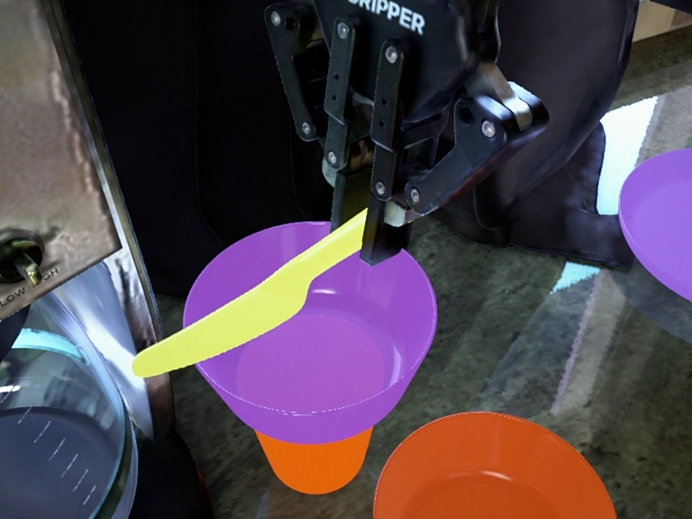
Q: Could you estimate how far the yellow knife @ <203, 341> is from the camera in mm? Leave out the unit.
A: 284
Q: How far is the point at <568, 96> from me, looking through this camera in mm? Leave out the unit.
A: 545
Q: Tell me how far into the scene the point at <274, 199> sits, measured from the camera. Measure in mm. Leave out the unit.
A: 536
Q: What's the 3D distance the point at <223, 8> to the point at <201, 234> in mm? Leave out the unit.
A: 161
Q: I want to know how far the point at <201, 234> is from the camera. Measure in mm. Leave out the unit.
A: 529
